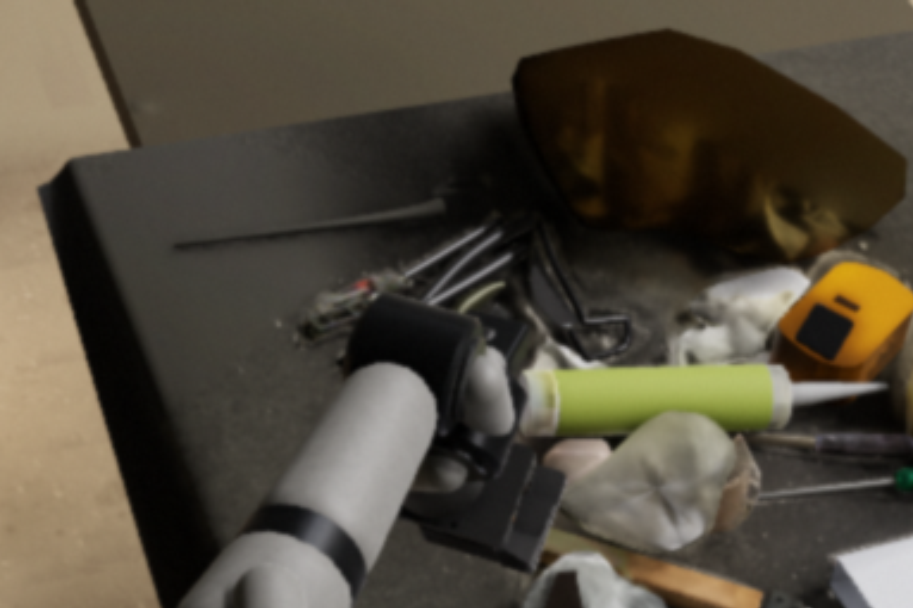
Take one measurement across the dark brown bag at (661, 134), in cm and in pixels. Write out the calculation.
Actual size ≈ 33.4 cm
Opposite edges: (517, 108), (905, 179)
Apparent size = √((905 − 517)² + (179 − 108)²) = 394 px
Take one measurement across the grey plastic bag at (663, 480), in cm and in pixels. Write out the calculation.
Actual size ≈ 8.9 cm
Opposite edges: (603, 460), (719, 499)
Apparent size = √((719 − 603)² + (499 − 460)²) = 122 px
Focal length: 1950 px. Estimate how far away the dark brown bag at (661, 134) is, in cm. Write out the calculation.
Depth = focal length × actual size ÷ apparent size = 1950 × 33.4 ÷ 394 = 165.3 cm
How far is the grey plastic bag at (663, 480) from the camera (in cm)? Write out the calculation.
Depth = focal length × actual size ÷ apparent size = 1950 × 8.9 ÷ 122 = 142.3 cm
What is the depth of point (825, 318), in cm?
155.9
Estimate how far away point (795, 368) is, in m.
1.551
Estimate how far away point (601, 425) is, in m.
1.485
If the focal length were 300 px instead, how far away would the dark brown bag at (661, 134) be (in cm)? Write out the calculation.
Depth = focal length × actual size ÷ apparent size = 300 × 33.4 ÷ 394 = 25.4 cm
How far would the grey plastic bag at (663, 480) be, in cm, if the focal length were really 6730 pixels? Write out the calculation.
Depth = focal length × actual size ÷ apparent size = 6730 × 8.9 ÷ 122 = 491.0 cm
